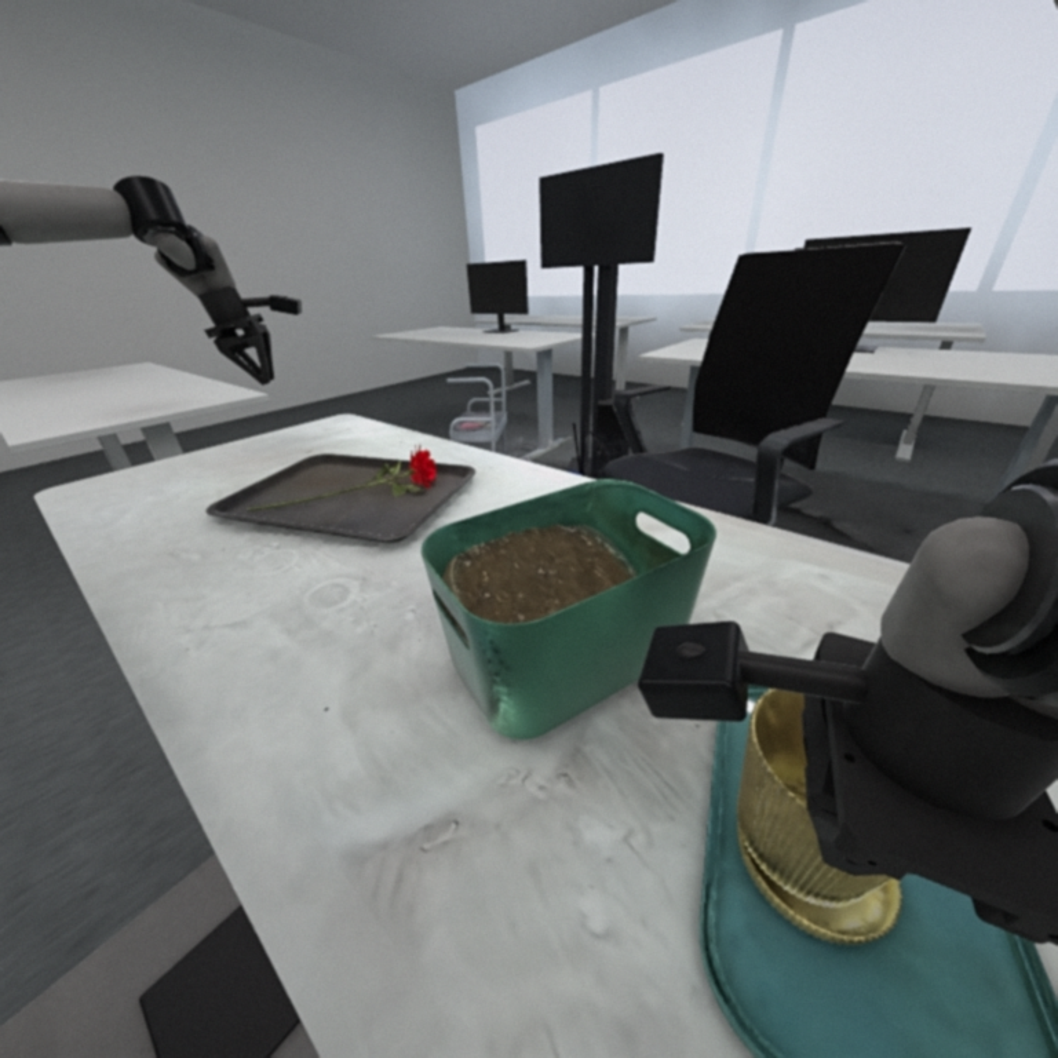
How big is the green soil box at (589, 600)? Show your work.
Actual size: about 24.2 cm
Endpoints: (446, 644), (708, 564)
Apparent size = sqrt((708 - 446)^2 + (644 - 564)^2) = 274 px
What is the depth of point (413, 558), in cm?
64.5
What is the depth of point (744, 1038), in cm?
22.5
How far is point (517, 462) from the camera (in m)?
0.965
